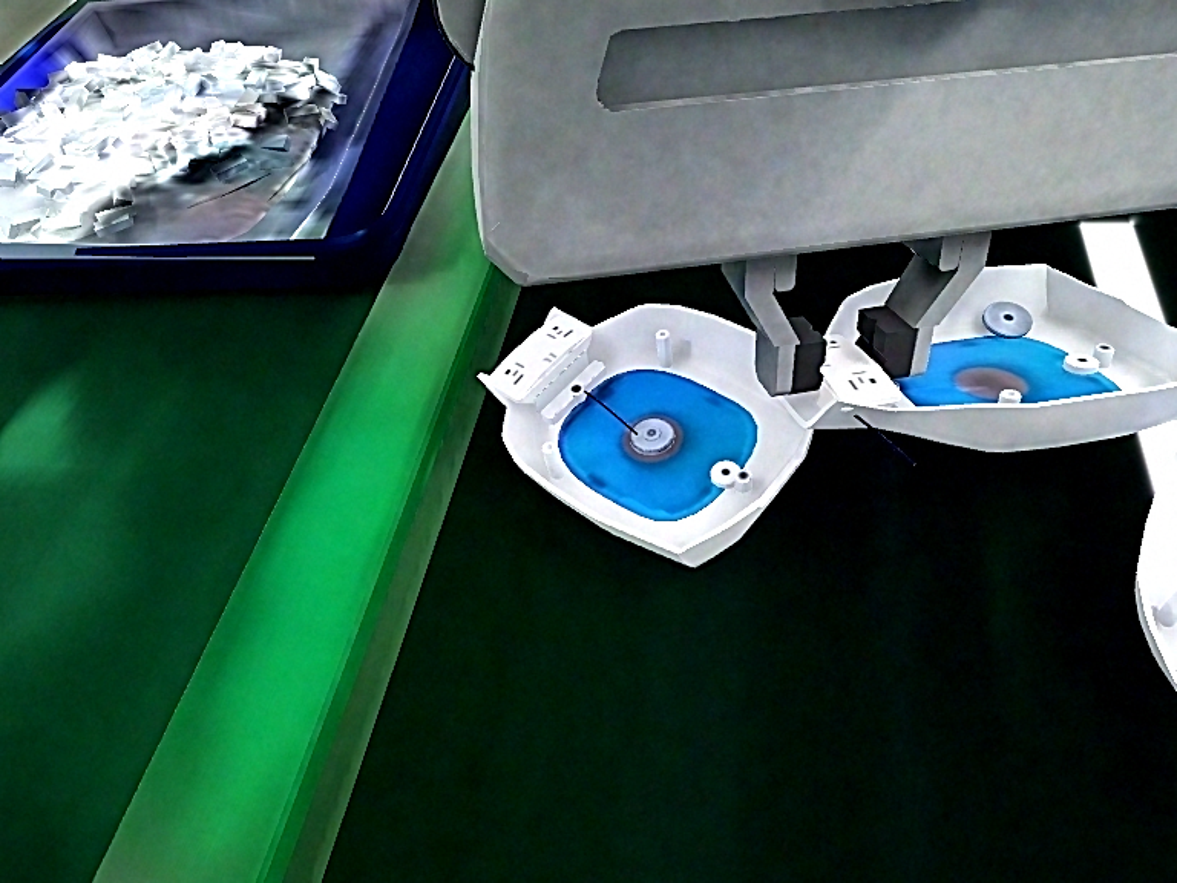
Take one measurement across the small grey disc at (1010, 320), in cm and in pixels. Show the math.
Actual size ~ 1.6 cm
Edge pixels: (982, 320), (1032, 320)
Apparent size = 1032 - 982 = 50 px
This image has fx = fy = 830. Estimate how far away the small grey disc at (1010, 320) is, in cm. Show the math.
Distance = focal length * actual size / apparent size = 830 * 1.6 / 50 = 26.6 cm
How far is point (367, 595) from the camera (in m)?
0.261
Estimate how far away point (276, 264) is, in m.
0.357
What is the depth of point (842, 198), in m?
0.200
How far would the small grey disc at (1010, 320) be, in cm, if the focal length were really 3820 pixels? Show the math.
Distance = focal length * actual size / apparent size = 3820 * 1.6 / 50 = 122.2 cm
